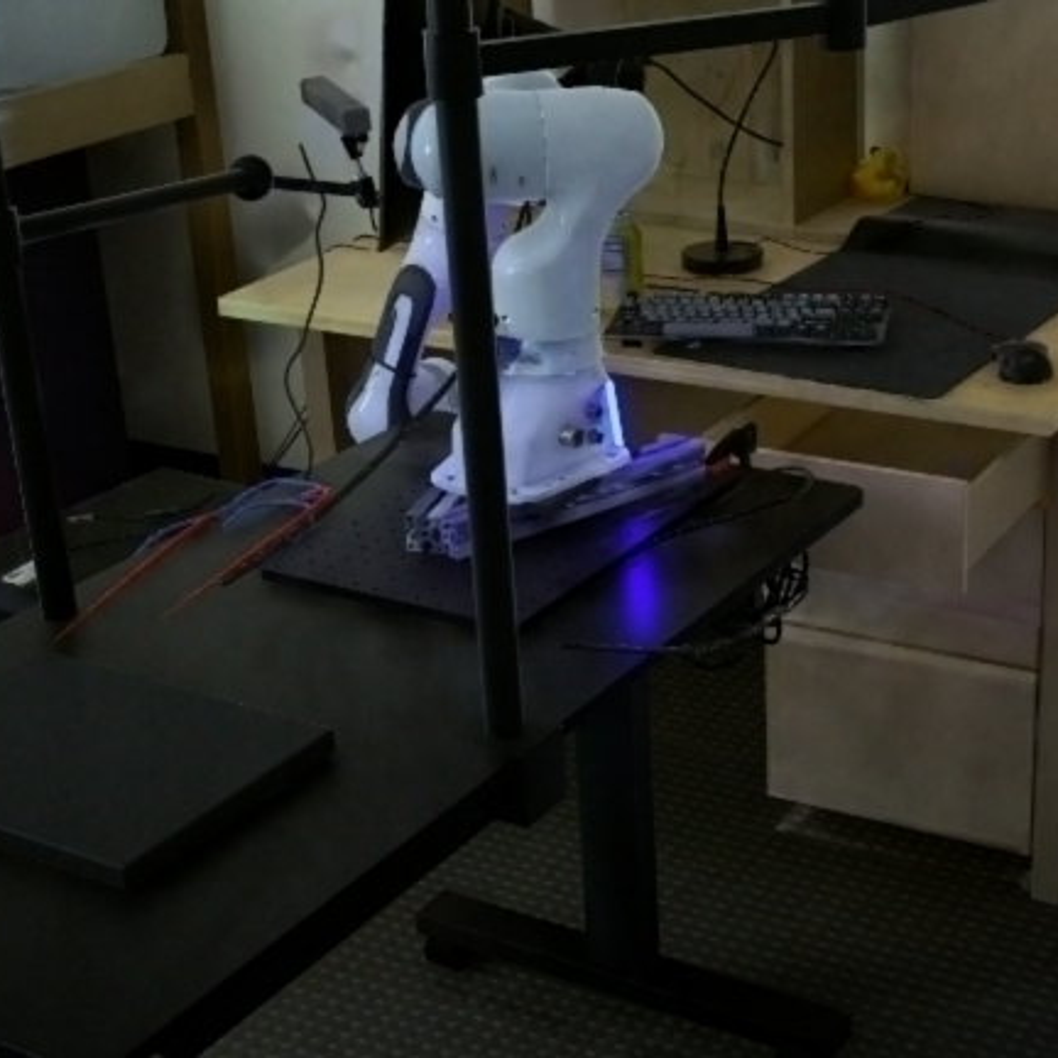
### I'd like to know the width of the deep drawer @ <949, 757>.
approx. 39 cm

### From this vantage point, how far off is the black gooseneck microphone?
approx. 301 cm

